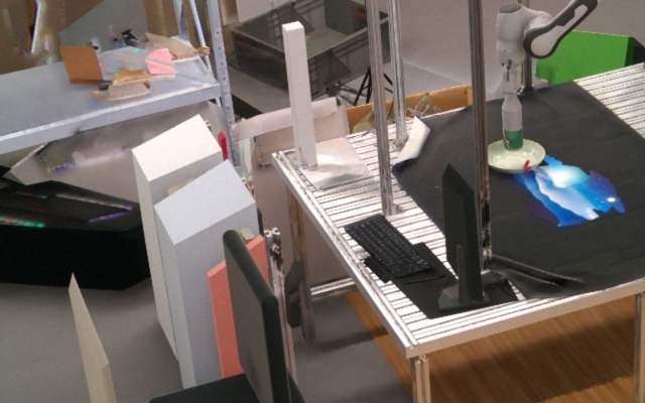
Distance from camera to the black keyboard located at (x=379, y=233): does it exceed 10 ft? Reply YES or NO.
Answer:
YES
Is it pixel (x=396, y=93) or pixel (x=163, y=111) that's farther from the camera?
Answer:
pixel (x=163, y=111)
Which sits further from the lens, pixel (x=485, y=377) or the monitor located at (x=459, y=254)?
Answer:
pixel (x=485, y=377)
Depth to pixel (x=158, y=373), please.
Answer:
18 ft
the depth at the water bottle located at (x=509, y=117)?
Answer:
16 ft
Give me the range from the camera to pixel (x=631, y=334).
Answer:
18 ft
